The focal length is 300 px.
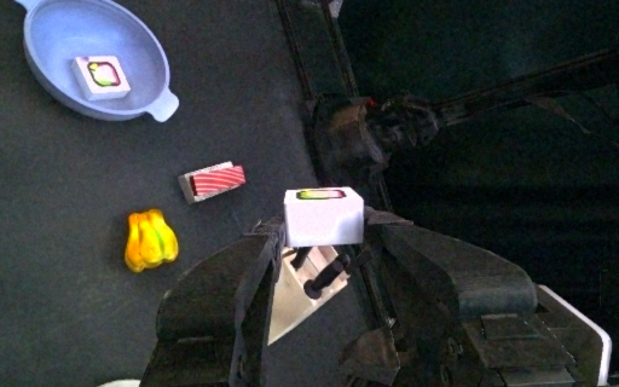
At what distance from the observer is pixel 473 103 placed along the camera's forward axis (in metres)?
0.45

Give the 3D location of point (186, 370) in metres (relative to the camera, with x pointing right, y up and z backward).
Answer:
(-0.027, -0.039, -0.065)

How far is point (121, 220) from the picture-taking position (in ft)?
1.05

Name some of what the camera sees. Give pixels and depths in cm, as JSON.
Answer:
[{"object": "knife", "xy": [302, 254], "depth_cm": 32.8}, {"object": "white block", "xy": [103, 69], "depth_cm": 30.8}]

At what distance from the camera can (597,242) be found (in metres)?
0.53

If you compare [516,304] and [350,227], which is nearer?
[516,304]

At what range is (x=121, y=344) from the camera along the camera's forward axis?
0.996 ft

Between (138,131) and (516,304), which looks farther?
(138,131)

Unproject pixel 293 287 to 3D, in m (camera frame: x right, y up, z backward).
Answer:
(-0.019, -0.108, -0.341)

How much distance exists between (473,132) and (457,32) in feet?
0.67

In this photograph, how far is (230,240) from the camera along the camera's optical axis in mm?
416

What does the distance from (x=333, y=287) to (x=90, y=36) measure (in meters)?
0.39

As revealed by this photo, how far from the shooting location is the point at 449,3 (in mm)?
556

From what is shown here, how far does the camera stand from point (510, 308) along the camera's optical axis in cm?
7.1

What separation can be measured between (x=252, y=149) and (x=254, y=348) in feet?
1.30

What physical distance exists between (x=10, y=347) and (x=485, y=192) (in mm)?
731

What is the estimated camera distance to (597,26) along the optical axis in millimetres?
488

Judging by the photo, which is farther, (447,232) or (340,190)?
(447,232)
